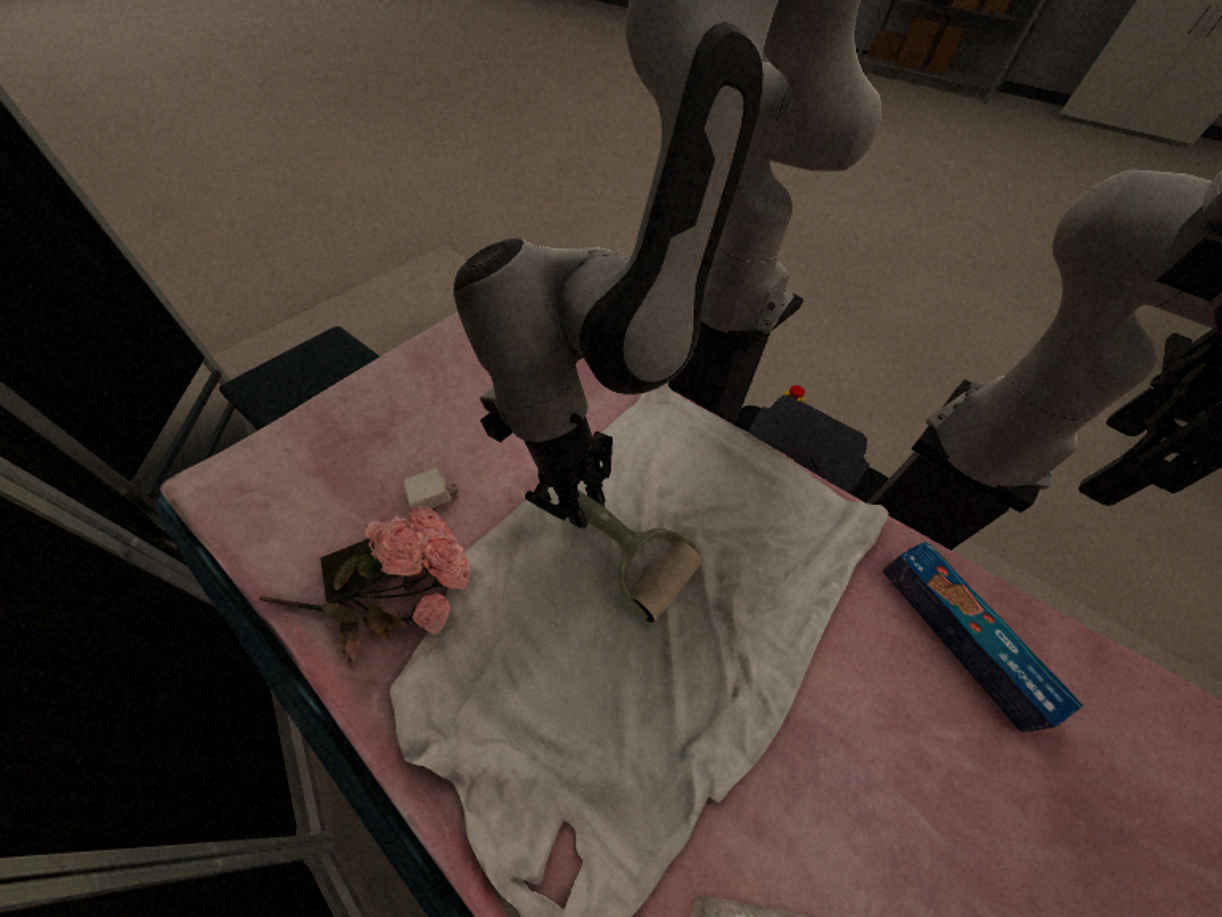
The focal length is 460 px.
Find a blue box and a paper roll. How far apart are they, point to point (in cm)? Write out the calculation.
Blue box: pixel (912, 570), depth ≈ 58.2 cm
Paper roll: pixel (684, 559), depth ≈ 57.7 cm
Gap in the image plane ≈ 28.8 cm
Depth gap = 58.2 - 57.7 = 0.5 cm
Total distance = sqrt(gap in the image plane^2 + depth gap^2) = sqrt(28.8^2 + 0.5^2) = 28.8 cm
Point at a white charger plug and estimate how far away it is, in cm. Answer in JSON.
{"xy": [420, 491], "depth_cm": 65.1}
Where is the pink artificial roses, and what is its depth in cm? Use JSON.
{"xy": [436, 553], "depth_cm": 51.7}
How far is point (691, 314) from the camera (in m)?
0.37
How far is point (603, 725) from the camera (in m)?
0.51
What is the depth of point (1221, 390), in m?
0.27
